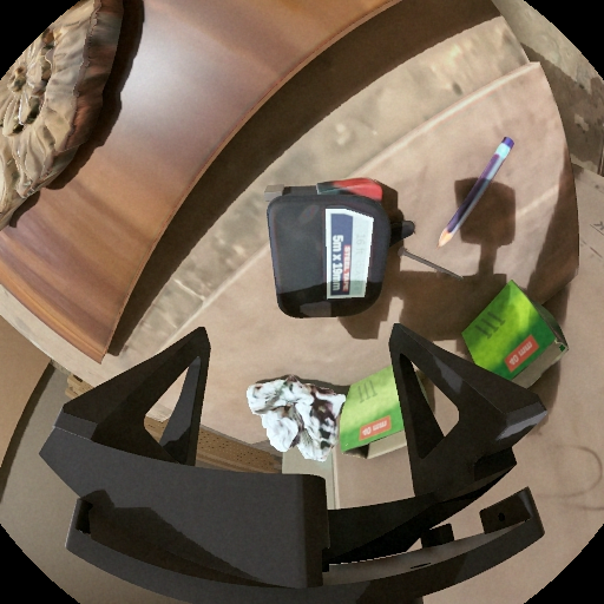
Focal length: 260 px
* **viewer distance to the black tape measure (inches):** 5.3
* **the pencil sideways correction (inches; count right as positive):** 4.8
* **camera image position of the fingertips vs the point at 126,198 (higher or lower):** lower
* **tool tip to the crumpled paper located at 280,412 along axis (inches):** 2.0
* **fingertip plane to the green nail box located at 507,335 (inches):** 1.2
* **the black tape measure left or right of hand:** right
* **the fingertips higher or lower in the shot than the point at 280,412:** higher
